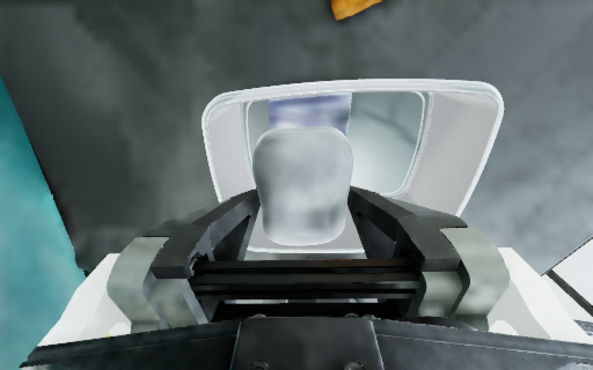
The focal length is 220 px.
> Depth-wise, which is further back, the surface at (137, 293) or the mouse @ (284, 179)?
mouse @ (284, 179)
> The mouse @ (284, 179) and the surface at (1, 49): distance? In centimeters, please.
28.3
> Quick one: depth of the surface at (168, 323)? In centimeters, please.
8.0
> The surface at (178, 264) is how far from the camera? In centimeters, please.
7.1
